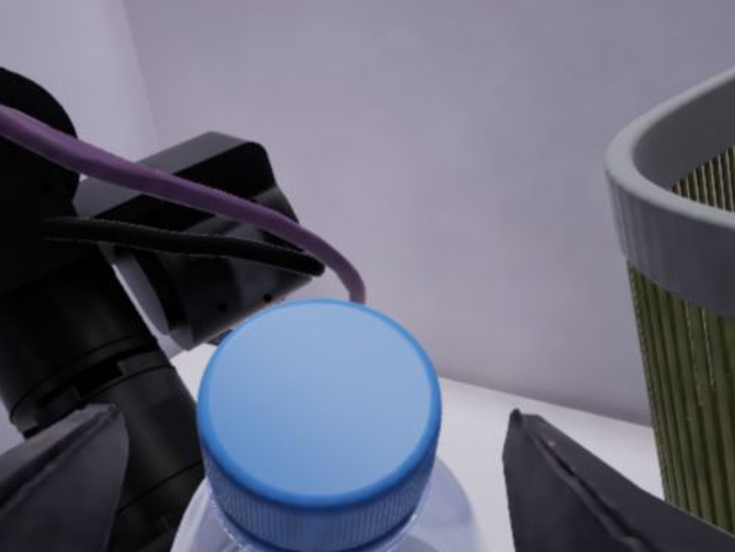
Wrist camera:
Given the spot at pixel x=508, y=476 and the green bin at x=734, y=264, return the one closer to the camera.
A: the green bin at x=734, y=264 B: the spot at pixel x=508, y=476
B
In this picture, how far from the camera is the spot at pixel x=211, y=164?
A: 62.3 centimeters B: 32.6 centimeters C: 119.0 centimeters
B
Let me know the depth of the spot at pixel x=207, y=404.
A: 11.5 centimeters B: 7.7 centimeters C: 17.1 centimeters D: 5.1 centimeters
A
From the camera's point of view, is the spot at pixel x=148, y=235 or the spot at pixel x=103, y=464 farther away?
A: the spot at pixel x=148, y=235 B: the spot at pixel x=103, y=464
A
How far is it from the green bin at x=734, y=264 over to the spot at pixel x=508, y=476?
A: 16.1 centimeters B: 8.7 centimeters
B
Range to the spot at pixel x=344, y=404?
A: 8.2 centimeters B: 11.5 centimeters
B
